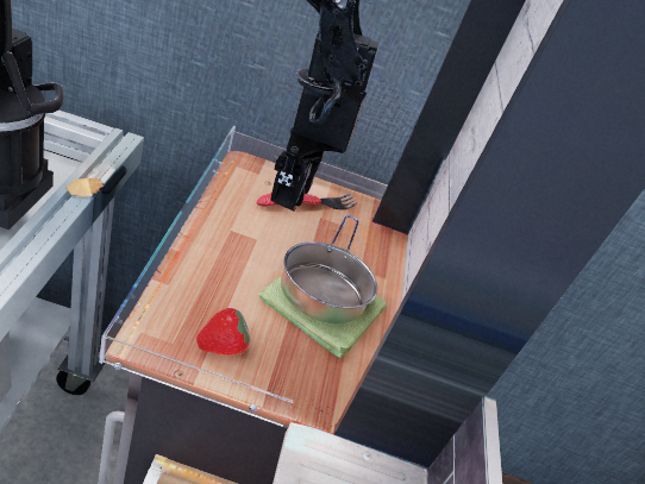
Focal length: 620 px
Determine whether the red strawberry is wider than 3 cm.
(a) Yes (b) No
a
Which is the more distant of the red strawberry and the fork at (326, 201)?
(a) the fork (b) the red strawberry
a
